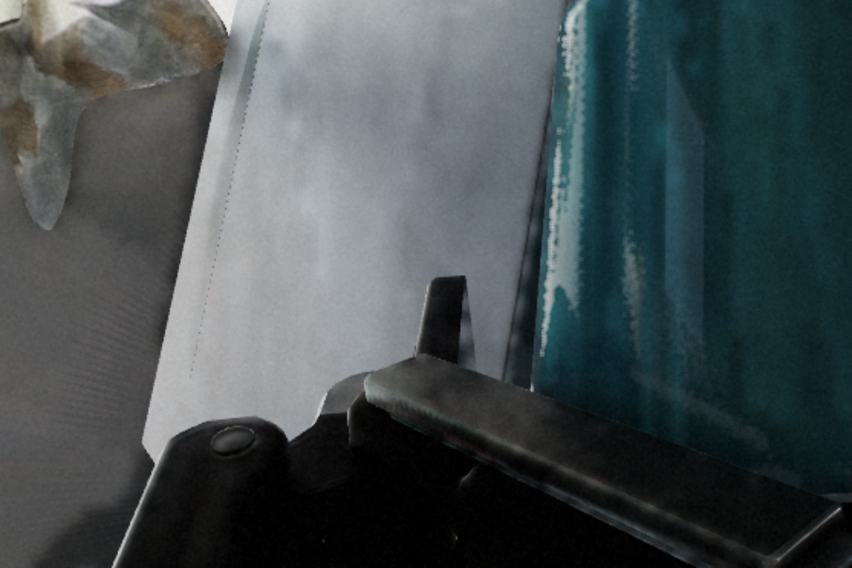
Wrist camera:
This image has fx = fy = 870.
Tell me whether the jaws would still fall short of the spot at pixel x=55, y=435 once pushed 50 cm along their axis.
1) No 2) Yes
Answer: 1
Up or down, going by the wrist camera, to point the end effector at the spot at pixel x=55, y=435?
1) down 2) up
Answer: 1
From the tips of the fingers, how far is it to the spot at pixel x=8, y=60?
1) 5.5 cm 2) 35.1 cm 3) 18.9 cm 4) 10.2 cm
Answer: 2
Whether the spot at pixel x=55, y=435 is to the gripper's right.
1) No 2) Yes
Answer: 1
